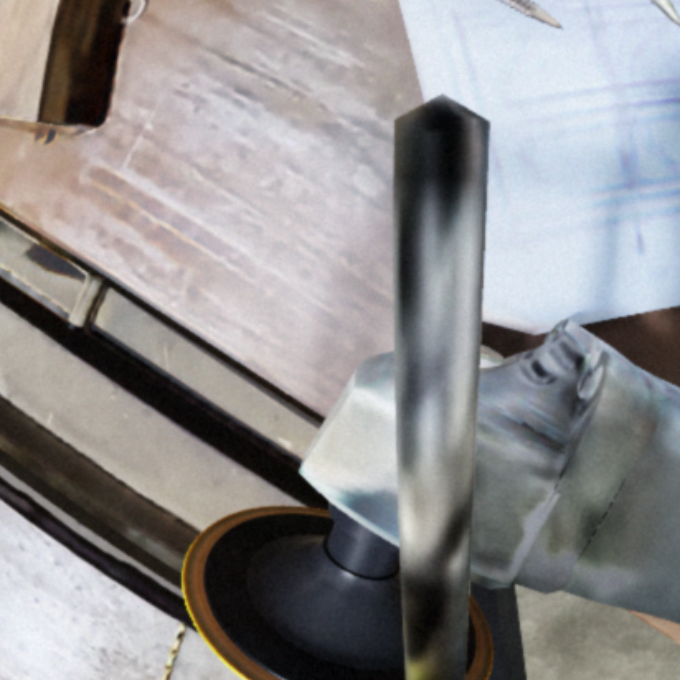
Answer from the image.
The grey angle grinder near (644, 533) has a depth from the camera of 11.7 centimetres.
Pixel (264, 438) has a depth from the camera of 32.4 centimetres.
Pixel (535, 223) has a depth from the camera of 17.4 centimetres.
Pixel (532, 456) has a depth from the camera of 11.9 centimetres.
